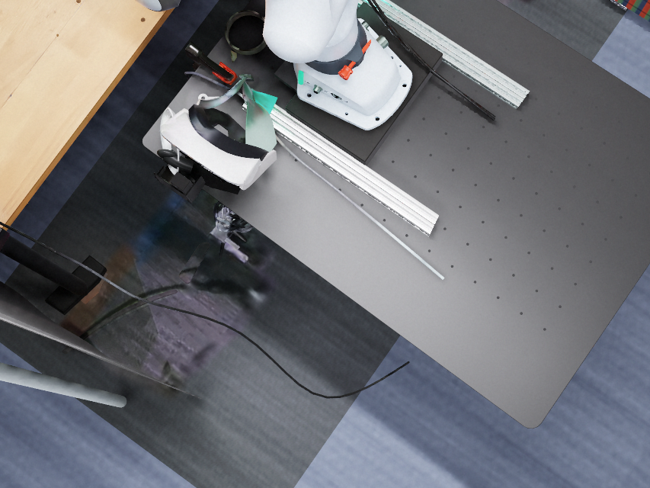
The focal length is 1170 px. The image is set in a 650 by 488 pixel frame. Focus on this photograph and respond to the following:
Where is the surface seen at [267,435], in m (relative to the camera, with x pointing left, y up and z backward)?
(0.142, -0.477, -2.924)

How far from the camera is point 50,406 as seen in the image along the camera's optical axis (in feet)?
9.730

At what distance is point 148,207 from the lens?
10.004 ft

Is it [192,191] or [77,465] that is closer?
[192,191]

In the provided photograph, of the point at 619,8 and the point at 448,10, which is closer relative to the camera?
the point at 448,10

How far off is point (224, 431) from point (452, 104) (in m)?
1.150

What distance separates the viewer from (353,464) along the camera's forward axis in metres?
2.900

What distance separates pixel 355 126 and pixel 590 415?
3.786ft

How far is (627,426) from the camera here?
2884 mm

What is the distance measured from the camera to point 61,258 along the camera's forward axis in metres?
3.035

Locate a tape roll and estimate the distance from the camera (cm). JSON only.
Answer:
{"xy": [244, 52], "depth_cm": 220.7}

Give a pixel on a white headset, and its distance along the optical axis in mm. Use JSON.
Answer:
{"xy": [232, 154], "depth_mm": 2021}

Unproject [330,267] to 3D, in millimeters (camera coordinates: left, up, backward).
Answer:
(-10, -42, -2141)

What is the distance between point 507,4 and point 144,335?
128.4 centimetres

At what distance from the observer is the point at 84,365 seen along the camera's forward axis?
298.0 centimetres

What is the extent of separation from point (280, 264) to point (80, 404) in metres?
0.616

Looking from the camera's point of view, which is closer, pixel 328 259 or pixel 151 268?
pixel 328 259

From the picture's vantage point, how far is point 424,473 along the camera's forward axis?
2887 millimetres

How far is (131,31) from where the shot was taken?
222.6 centimetres
